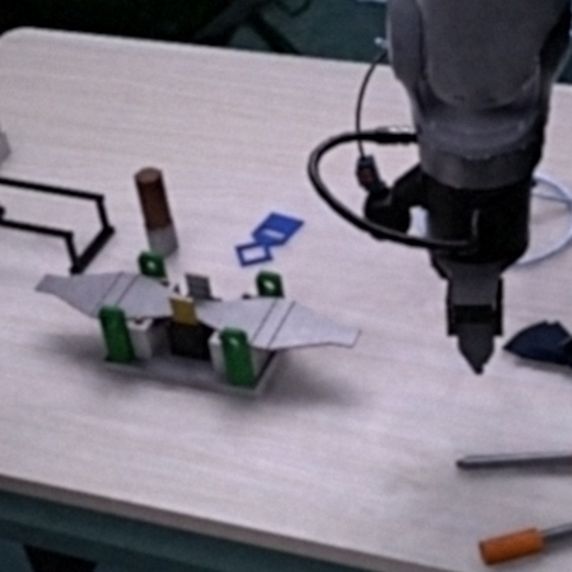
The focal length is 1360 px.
* **distance camera to the jig at (161, 362):** 42 in
* **the flat strip at (283, 326) depth (from camera):** 40 in
* **pixel (318, 288) z distance from camera:** 44 in
* **pixel (229, 463) distance from viewpoint:** 39 in
* **pixel (220, 121) z distance from camera:** 53 in
* **closer: pixel (159, 141) or pixel (292, 404):** Pixel (292, 404)
* **sensor-to-pixel (120, 235) distance:** 48 in
* **viewer distance to pixel (282, 295):** 42 in
